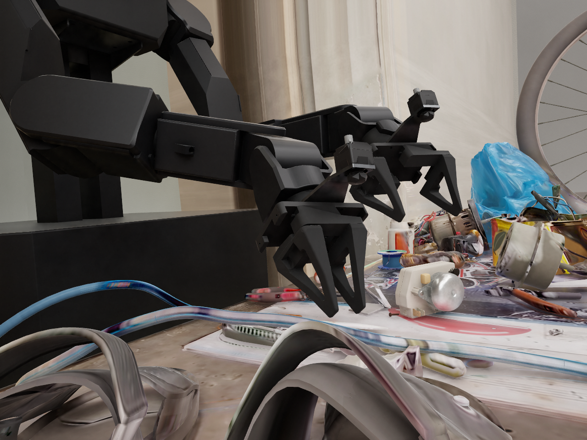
Do you think the surface at [300, 172] or the blue hose at [168, 314] is closer to the camera? the blue hose at [168, 314]
Do you think the surface at [47, 368] or the surface at [43, 295] is closer to the camera? the surface at [47, 368]
Do you think the surface at [203, 349] or the surface at [171, 306] is closer to the camera? the surface at [203, 349]
Let me know the depth of the surface at [463, 279]. [metres] about 0.664 m
Tell me the distance from the camera to the surface at [99, 294]. [metres] about 0.623 m
